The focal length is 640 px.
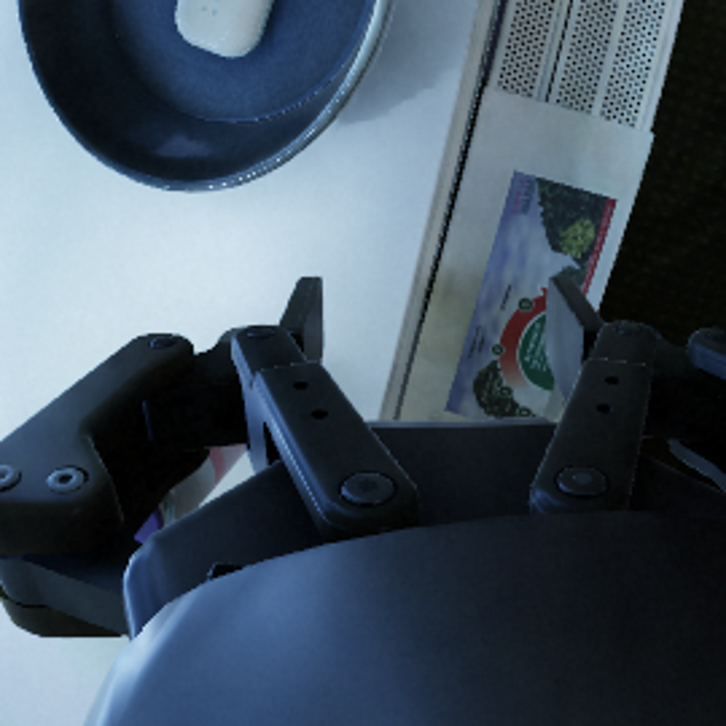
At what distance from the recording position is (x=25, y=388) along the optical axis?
43.0 centimetres

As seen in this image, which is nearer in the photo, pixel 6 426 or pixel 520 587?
pixel 520 587

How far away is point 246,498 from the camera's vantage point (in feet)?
0.268

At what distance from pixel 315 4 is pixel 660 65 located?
0.813 feet

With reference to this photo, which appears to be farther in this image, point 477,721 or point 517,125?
point 517,125

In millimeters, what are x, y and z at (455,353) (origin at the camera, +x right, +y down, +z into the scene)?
(71, -7, 488)

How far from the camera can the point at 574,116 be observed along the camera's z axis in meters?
0.382

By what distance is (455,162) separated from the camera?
418 mm

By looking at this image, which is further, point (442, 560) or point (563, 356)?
point (563, 356)

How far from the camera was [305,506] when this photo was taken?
8.0 centimetres

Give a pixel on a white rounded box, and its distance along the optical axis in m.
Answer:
(235, 12), 0.233 m

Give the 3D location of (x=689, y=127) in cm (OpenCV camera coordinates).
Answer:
(52.1, -35.2, 86.1)

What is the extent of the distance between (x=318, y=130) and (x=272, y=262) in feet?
0.362

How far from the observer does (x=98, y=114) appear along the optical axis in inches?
10.07

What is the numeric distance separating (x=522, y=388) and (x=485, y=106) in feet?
0.708

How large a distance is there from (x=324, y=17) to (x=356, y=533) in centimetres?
23.3

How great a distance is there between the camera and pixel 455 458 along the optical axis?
0.293 feet

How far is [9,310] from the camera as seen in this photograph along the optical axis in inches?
15.81
